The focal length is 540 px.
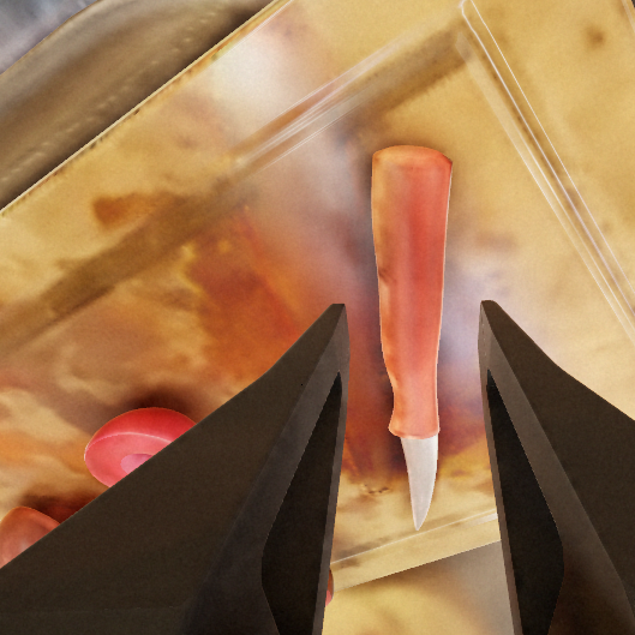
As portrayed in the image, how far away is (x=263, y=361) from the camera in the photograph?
0.519ft

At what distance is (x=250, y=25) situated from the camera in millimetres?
96

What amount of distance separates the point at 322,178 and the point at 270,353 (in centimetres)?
5.8

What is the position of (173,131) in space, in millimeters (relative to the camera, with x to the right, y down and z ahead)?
(-28, -39, 113)

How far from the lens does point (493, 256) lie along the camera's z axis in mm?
121

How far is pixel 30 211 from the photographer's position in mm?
134

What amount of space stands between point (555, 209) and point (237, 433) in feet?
0.27

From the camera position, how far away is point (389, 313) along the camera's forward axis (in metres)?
0.13

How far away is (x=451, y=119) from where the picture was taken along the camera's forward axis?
0.10 m

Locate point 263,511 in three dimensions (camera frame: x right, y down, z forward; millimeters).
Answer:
(-5, 21, 67)

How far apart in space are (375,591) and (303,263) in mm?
172

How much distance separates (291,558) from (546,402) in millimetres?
53

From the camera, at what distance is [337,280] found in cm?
13.4

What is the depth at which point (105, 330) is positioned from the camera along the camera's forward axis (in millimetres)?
158

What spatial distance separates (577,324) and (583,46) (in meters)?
0.07

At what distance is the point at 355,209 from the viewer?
11.9 centimetres

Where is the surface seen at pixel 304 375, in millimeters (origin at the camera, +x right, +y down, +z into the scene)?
(-1, 8, 86)
